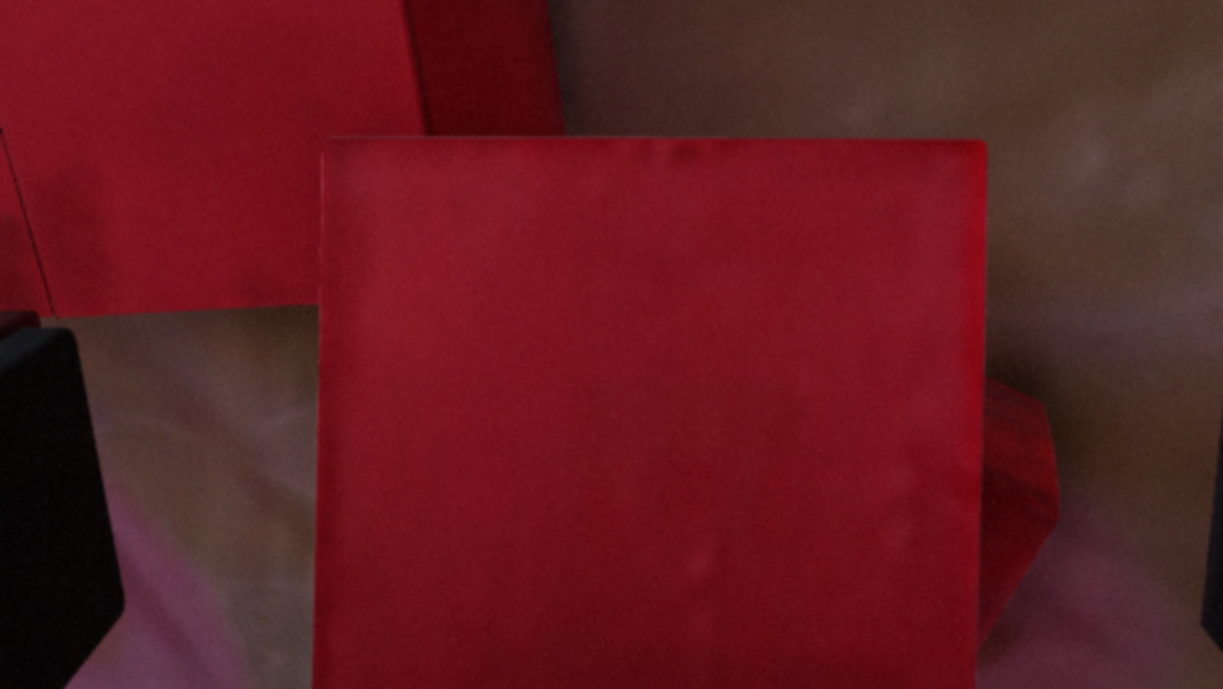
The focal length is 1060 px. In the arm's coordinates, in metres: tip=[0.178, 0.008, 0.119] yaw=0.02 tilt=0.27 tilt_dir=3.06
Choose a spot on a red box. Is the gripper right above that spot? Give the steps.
Red box: pixel (773, 364)
Spot straight below the gripper: (740, 336)
Gap right in the picture: about 0.004 m
Gap up in the picture: about -0.003 m
Picture right, in the arm's axes = (cos(yaw), sin(yaw)) = (cos(0.02), sin(0.02)) = (1.000, 0.020)
Picture up, in the arm's axes = (-sin(yaw), cos(yaw)) = (-0.020, 1.000)
Move = gap right * picture right + gap up * picture up = 0.004 * (1.000, 0.020) + (-0.003) * (-0.020, 1.000) = (0.004, -0.003) m
Goal = tip + move = (0.178, 0.008) + (0.004, -0.003) = (0.182, 0.005) m
Length of the move = sqrt(0.004^2 + (-0.003)^2) = 0.005 m
Lined up (within 0.02 m)? 0.005 < 0.02, so yes
